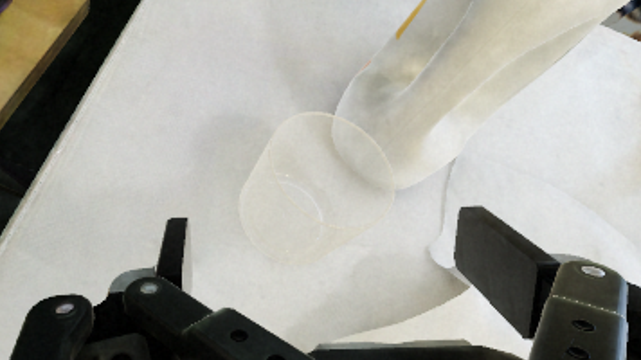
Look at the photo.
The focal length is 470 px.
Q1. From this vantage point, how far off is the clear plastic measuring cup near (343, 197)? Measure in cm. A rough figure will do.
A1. Estimated at 29 centimetres.

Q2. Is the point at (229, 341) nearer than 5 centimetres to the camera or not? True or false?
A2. False.

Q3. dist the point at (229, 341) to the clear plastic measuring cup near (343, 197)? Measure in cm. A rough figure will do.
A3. About 20 centimetres apart.

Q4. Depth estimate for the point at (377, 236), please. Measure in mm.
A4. Roughly 306 millimetres from the viewpoint.

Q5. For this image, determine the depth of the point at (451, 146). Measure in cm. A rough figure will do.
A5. Somewhere near 31 centimetres.

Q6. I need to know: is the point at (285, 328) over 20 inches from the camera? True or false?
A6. False.

